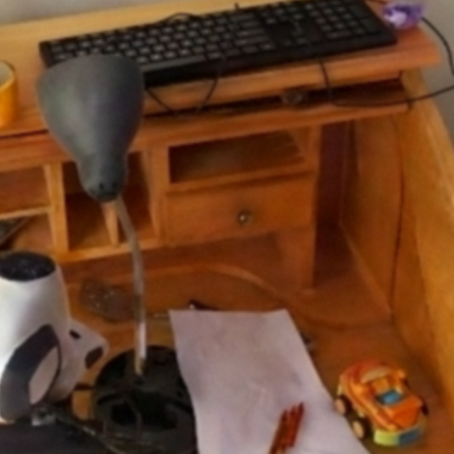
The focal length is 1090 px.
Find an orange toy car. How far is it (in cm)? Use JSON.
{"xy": [378, 410], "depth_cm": 137.4}
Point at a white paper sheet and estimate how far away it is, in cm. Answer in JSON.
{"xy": [230, 357], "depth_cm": 145.3}
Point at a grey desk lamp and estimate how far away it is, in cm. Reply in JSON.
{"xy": [90, 130], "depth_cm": 118.4}
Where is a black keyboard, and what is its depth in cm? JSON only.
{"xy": [332, 31], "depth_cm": 141.4}
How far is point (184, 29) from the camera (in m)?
1.428
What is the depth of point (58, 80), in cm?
120.1
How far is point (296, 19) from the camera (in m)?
1.438
